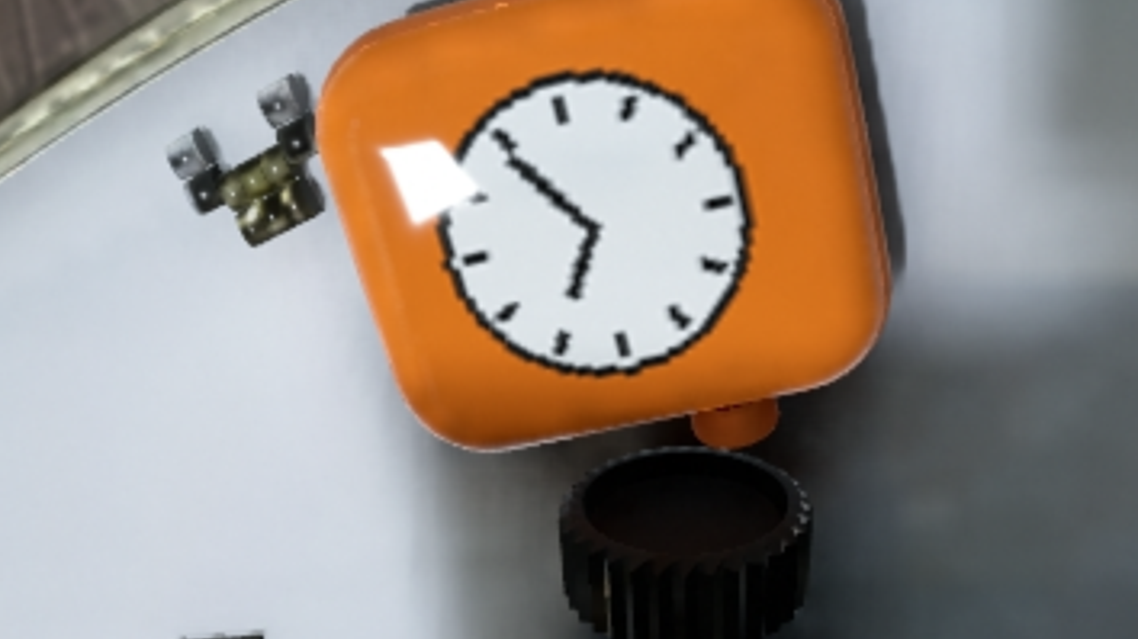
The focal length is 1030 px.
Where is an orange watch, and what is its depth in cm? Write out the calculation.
Location: (522, 191)
Edge pixels: (360, 276), (870, 158)
Size in pixels = √((870 - 360)² + (276 - 158)²) = 523 px
Real size ≈ 3.8 cm
Distance from the camera = focal length × real size / size in pixels = 1030 × 3.8 / 523 = 7.5 cm
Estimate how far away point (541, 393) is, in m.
0.078
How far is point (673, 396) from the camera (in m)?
0.078
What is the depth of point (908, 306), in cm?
8.8
